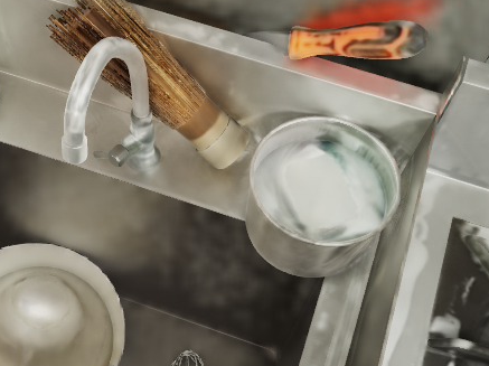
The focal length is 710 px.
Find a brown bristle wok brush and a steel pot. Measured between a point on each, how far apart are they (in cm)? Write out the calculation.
Brown bristle wok brush: pixel (96, 20), depth: about 73.3 cm
Steel pot: pixel (319, 216), depth: about 77.1 cm
Offset across the image: about 31.1 cm
Depth offset = 77.1 - 73.3 = 3.8 cm
Straight-line distance = sqrt(offset across the image^2 + depth offset^2) = sqrt(31.1^2 + 3.8^2) = 31.3 cm
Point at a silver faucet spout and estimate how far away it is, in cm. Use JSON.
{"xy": [72, 127], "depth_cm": 61.3}
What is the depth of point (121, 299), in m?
1.166
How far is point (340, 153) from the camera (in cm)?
80.4
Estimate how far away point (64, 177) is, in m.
0.904
